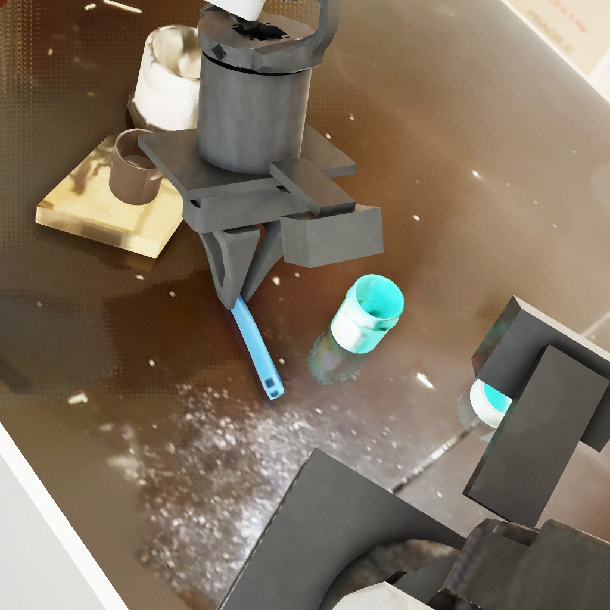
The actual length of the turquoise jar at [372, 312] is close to 51 millimeters.
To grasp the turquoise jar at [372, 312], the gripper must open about 34 millimeters.
